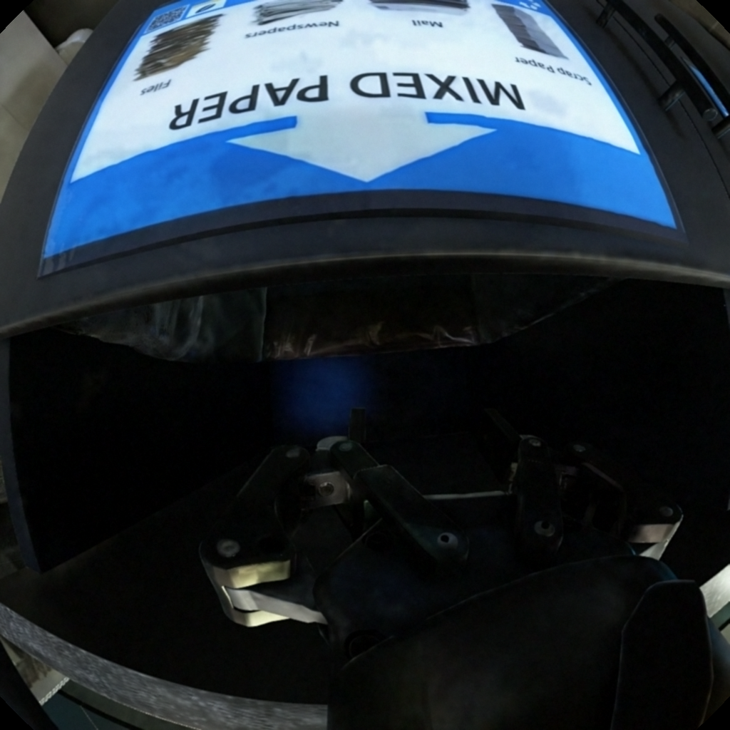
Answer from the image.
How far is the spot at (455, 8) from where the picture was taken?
10.9 centimetres

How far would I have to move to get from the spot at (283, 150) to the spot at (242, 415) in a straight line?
48.3 centimetres

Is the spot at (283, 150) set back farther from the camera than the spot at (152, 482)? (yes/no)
no

